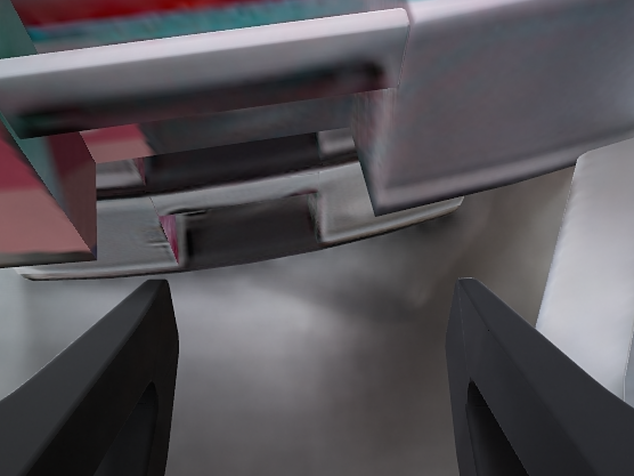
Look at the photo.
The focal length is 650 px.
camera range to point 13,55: 8 centimeters.
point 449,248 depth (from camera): 23 centimeters.
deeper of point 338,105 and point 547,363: Point 338,105.
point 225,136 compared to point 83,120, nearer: Point 83,120.
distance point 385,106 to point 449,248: 15 centimeters.
